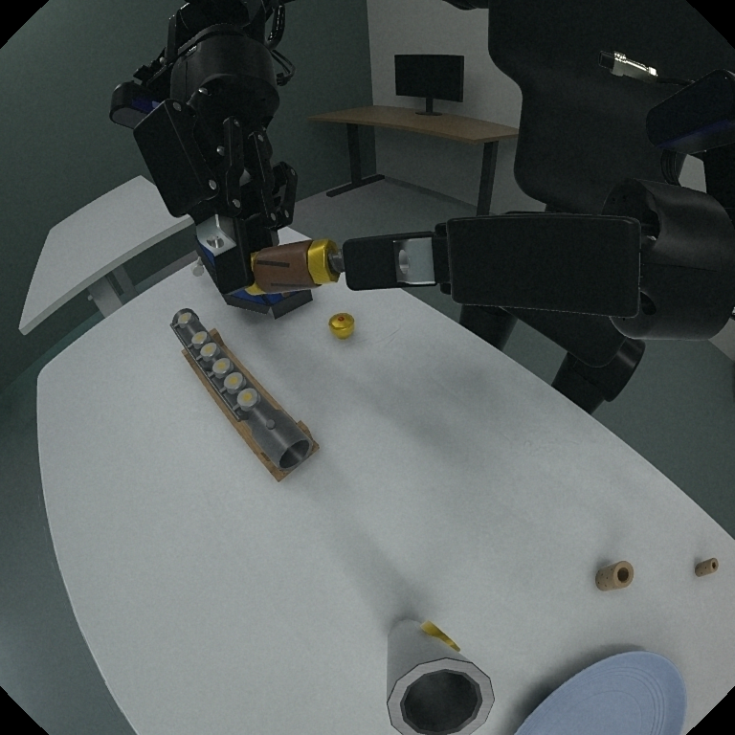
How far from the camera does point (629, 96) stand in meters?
0.18

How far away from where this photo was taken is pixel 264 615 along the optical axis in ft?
0.72

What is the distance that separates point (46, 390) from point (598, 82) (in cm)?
88.5

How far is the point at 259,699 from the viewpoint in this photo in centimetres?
16.9

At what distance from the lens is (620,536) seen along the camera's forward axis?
0.23 meters

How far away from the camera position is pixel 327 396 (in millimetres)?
363

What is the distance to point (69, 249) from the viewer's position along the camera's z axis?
804 millimetres

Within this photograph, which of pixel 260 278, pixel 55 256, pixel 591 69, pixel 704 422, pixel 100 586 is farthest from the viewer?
pixel 704 422

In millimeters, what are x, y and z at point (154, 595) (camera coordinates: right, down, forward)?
(-204, 219, 223)

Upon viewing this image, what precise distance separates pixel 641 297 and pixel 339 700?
330 millimetres

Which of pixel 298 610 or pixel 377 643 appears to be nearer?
pixel 377 643

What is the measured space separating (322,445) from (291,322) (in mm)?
192

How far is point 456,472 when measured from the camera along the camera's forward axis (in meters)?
0.30

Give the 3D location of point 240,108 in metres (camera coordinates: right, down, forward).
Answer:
(-0.081, -0.166, 0.159)

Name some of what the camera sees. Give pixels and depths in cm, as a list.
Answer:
- grey tube (416,679): 6.6 cm

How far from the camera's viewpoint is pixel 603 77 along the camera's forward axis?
18.4 cm

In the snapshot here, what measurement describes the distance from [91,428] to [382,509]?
0.40 m

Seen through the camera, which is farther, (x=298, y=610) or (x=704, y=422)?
(x=704, y=422)
